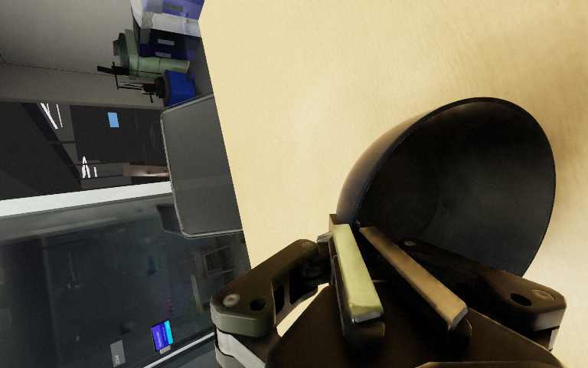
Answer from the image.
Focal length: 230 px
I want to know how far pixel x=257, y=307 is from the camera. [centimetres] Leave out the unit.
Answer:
8.5
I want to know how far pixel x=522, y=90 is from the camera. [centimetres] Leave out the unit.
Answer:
20.9
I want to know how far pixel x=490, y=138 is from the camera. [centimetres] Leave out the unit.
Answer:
18.3
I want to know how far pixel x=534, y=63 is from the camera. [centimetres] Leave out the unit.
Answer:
20.1
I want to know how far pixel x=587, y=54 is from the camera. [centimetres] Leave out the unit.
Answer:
17.9
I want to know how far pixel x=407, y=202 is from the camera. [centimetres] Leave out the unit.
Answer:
21.9
